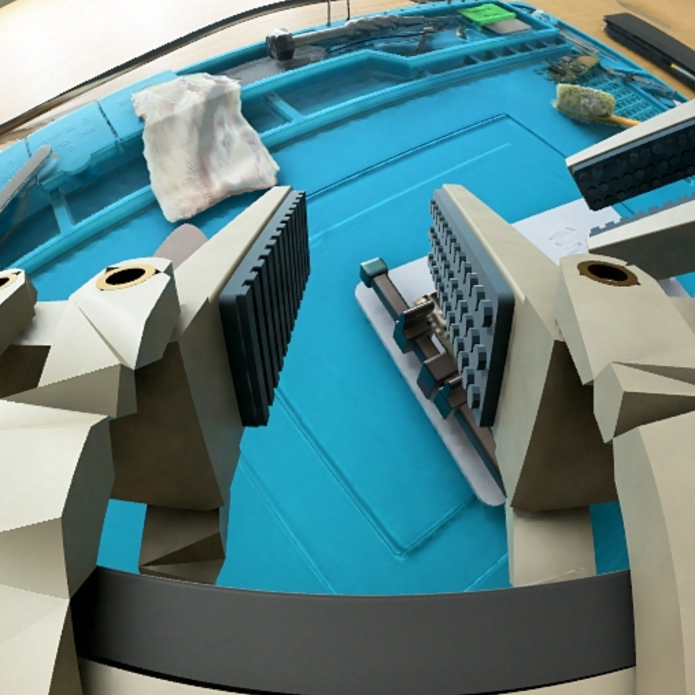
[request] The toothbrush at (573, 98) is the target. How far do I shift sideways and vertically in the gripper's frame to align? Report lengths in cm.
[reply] Go 10.9 cm right and 3.6 cm up.
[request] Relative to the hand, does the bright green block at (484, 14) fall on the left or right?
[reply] My answer: right.
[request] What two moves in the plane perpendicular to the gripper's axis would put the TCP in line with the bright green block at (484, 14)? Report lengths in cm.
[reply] It's 8.3 cm right and 9.4 cm up.
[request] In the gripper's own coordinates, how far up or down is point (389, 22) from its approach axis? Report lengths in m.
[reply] Move the gripper 0.074 m up.
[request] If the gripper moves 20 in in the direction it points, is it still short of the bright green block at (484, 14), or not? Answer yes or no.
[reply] no
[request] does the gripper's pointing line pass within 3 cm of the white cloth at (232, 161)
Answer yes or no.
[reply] no
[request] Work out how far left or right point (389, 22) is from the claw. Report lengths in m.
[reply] About 0.013 m right.
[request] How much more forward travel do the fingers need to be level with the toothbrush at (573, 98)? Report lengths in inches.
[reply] 5.8 in from the fingertips.
